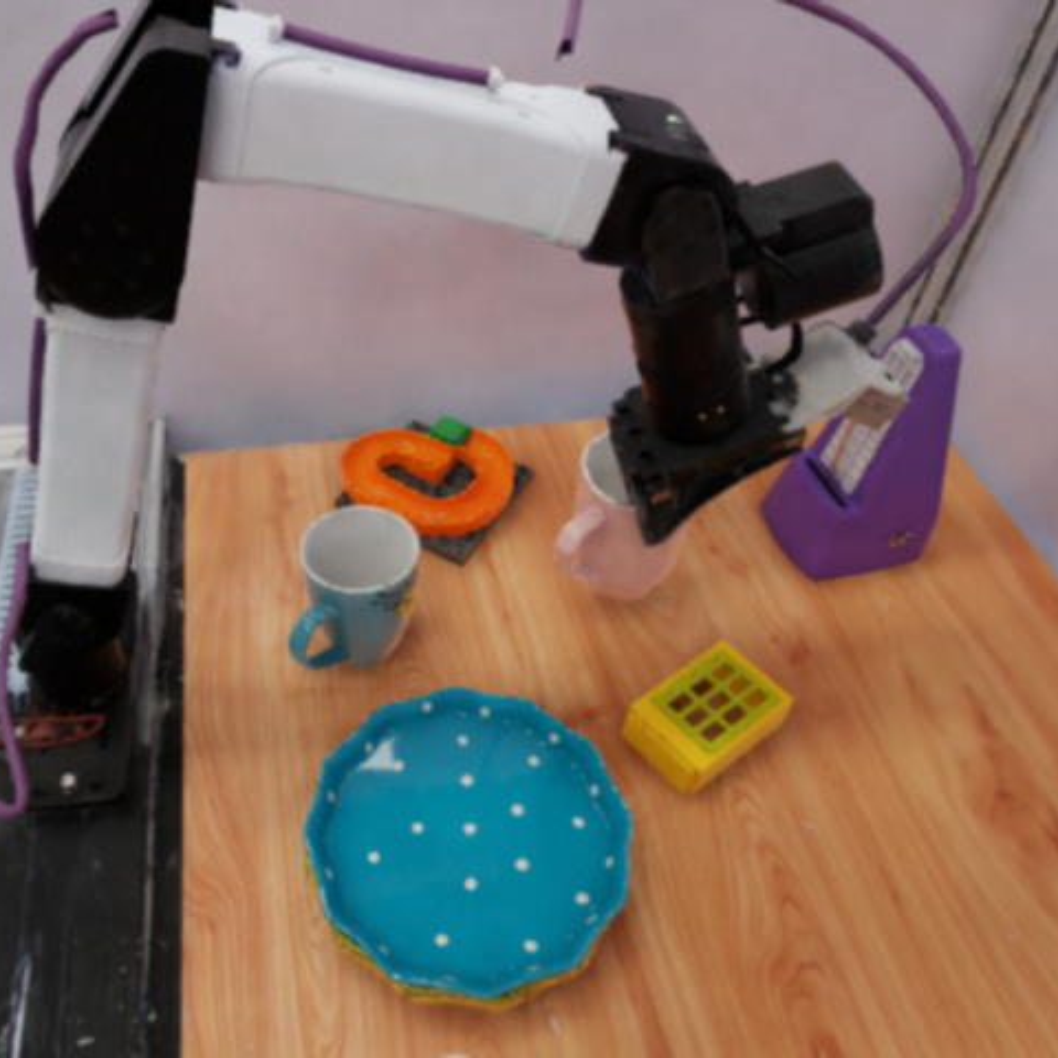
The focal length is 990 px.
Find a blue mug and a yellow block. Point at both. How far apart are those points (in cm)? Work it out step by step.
Blue mug: at (378, 596), depth ≈ 66.0 cm
Yellow block: at (691, 770), depth ≈ 64.9 cm
Offset across the image ≈ 23.5 cm
Depth offset = 66.0 − 64.9 = 1.1 cm
Straight-line distance = √(offset across the image² + depth offset²) = √(23.5² + 1.1²) = 23.5 cm
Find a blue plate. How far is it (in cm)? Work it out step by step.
Pixel: (516, 887)
Opposite edges: (317, 886), (623, 798)
Size in the image = √((623 − 317)² + (886 − 798)²) = 318 px
Actual size ≈ 19.5 cm
Distance from the camera = focal length × actual size ÷ size in the image = 990 × 19.5 ÷ 318 = 60.7 cm
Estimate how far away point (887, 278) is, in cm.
93.9
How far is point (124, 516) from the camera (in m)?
0.56
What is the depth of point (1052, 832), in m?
0.65
